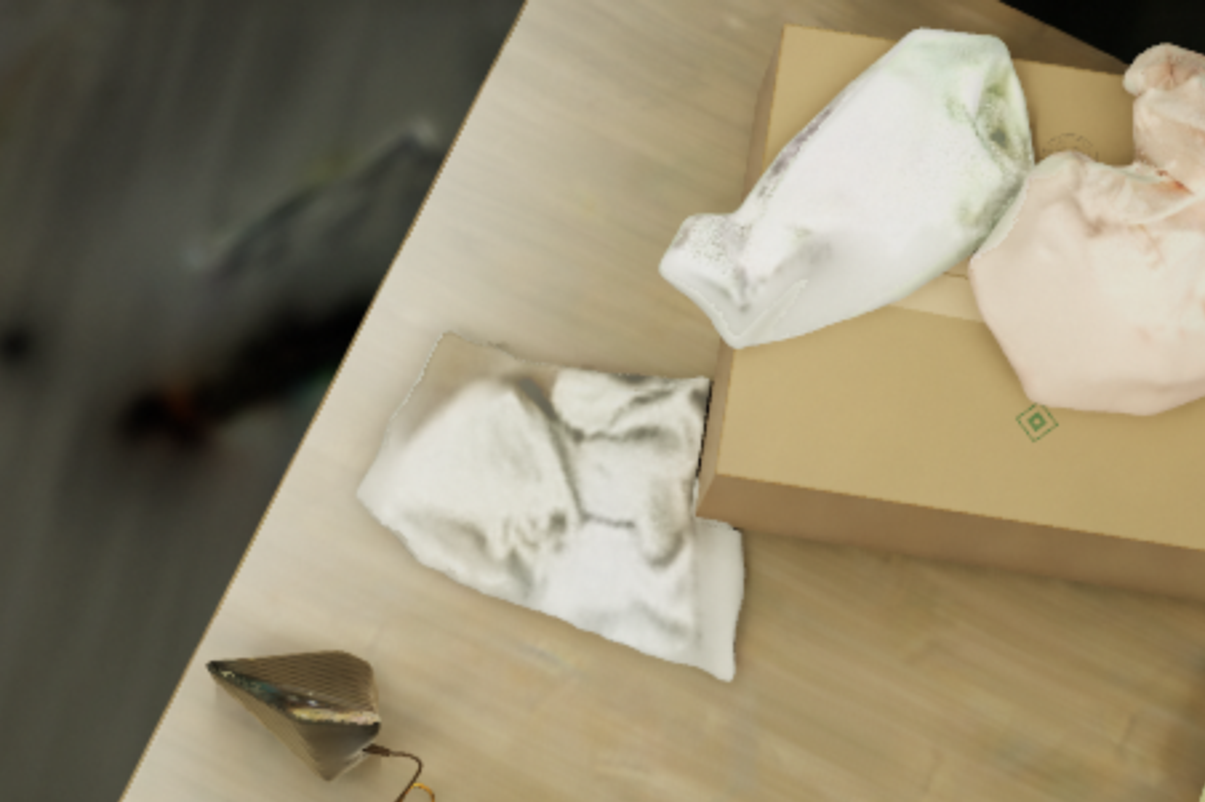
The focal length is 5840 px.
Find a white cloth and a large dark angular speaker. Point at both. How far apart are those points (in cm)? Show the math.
White cloth: at (473, 472), depth ≈ 459.3 cm
Large dark angular speaker: at (342, 694), depth ≈ 447.3 cm
Offset across the image ≈ 20.0 cm
Depth offset = 459.3 − 447.3 = 12.0 cm
Distance = √(offset across the image² + depth offset²) = √(20.0² + 12.0²) = 23.3 cm
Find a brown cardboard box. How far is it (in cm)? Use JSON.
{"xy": [947, 440], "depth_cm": 436.9}
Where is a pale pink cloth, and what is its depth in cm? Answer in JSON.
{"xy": [1182, 267], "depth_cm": 433.2}
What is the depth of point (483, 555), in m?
4.598
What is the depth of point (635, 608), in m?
4.599
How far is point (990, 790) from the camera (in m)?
4.605
